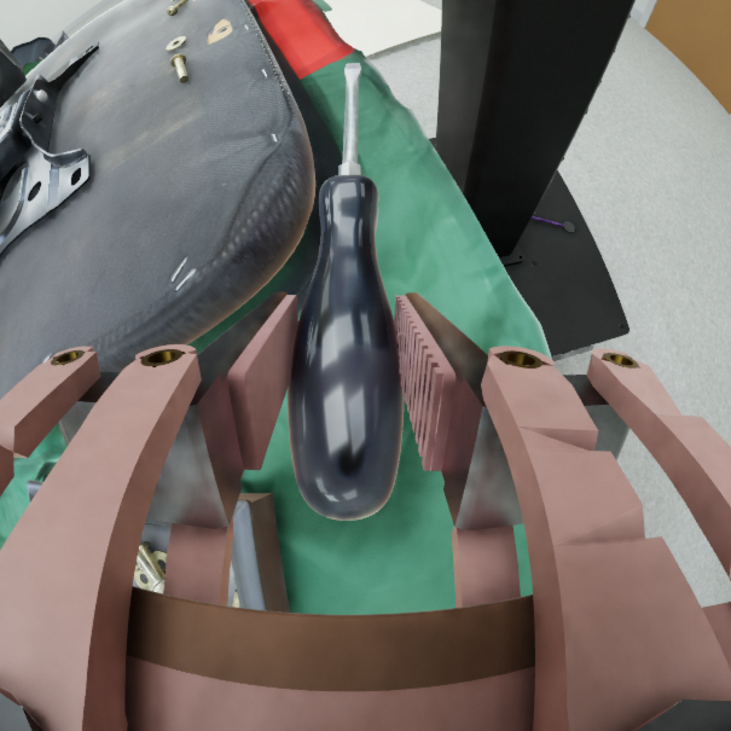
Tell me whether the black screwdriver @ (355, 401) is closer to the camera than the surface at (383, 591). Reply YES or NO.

YES.

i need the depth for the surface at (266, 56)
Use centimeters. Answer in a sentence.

The camera is separated from the surface at (266, 56) by 15 cm.

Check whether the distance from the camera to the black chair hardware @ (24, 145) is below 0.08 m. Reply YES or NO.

NO.

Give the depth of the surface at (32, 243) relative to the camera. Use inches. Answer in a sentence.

Measured from the camera, the surface at (32, 243) is 6 in away.

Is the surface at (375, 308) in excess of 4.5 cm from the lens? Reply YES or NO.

YES.

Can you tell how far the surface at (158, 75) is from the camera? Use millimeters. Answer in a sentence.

In camera coordinates, the surface at (158, 75) has a depth of 165 mm.

